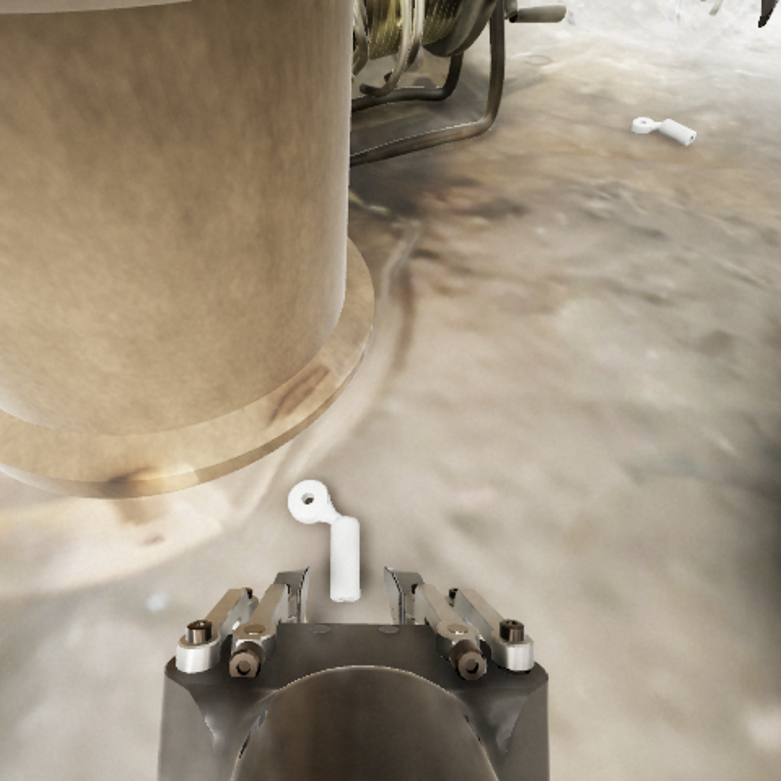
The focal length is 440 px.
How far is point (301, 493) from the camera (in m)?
0.24
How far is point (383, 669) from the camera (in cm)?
8.3
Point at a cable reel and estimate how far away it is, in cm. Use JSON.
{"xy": [375, 36], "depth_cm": 42.7}
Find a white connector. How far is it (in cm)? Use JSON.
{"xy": [344, 542], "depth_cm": 22.4}
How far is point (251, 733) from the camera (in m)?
0.08
